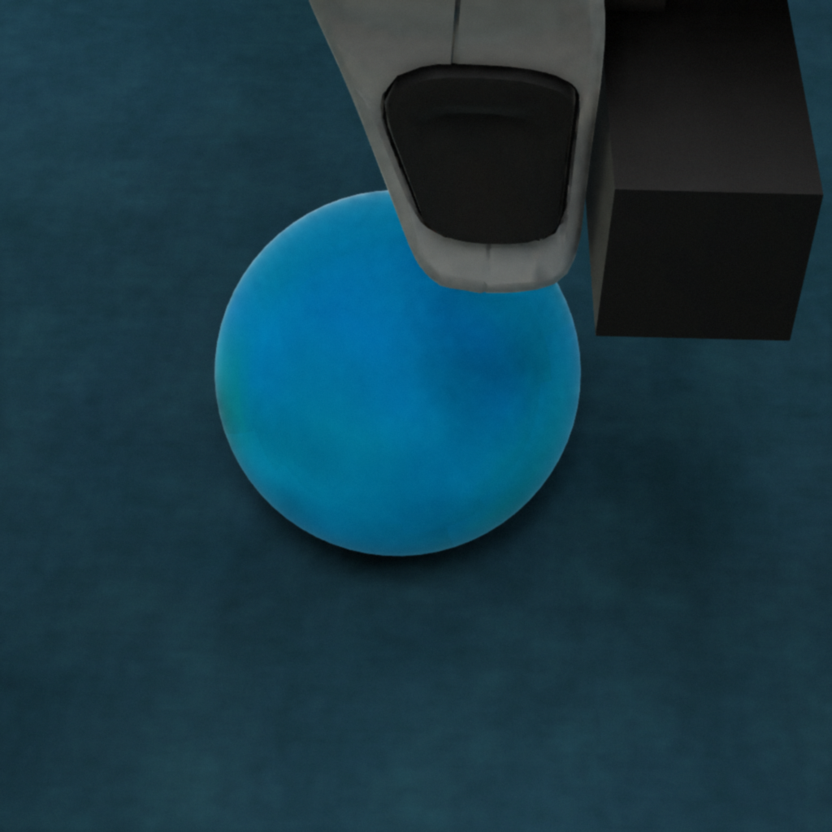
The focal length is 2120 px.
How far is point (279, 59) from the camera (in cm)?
49.4
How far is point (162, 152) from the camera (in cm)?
47.0
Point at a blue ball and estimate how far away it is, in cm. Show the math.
Position in the image: (444, 396)
Opposite edges: (231, 297), (551, 472)
Size in pixels = sqrt((551 - 231)^2 + (472 - 297)^2) = 365 px
True size: about 6.3 cm
Depth = focal length * true size / size in pixels = 2120 * 6.3 / 365 = 36.6 cm
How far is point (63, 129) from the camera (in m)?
0.477
